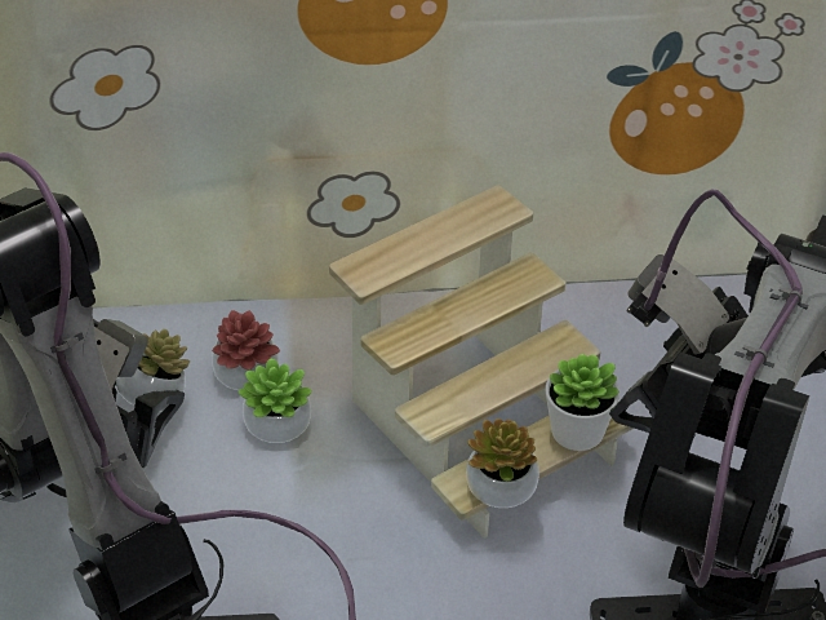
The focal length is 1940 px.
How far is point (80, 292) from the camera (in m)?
1.421
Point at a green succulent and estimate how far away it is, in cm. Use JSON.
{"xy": [586, 390], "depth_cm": 171.7}
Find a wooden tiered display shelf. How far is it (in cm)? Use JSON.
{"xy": [385, 389], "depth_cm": 178.2}
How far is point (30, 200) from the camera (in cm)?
144.9
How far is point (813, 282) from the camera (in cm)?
141.3
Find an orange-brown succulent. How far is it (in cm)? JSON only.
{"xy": [509, 465], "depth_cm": 166.7}
